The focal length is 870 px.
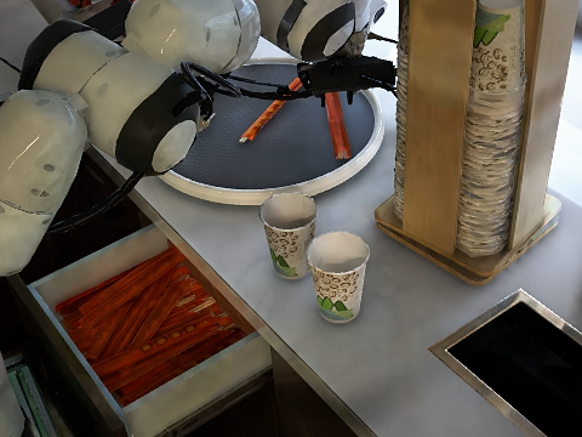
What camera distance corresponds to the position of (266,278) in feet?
4.426

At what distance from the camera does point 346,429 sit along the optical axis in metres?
1.201

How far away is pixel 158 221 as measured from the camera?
59.00 inches

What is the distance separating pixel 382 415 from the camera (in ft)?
3.747

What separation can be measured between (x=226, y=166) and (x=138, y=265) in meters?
0.242

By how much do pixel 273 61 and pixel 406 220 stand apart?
594 mm

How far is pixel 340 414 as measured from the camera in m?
1.186

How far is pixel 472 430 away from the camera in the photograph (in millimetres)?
1117

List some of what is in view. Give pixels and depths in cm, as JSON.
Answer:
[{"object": "red chopstick packet", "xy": [335, 111], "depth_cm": 164.0}, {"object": "wooden paper cup holder", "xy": [428, 78], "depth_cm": 116.1}, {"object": "pack", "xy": [121, 329], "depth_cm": 145.4}, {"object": "open white drawer", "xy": [193, 404], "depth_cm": 133.5}]

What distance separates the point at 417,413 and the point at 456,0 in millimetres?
531

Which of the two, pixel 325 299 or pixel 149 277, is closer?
pixel 325 299

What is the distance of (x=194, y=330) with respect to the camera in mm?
1450

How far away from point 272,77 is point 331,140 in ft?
0.835

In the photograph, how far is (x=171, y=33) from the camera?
0.942 m

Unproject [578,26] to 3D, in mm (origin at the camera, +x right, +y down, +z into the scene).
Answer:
(626, -418, 1881)

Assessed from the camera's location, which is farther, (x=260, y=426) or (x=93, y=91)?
(x=260, y=426)

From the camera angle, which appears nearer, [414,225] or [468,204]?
[468,204]

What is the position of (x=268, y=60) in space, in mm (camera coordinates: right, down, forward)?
(-46, -328, 1793)
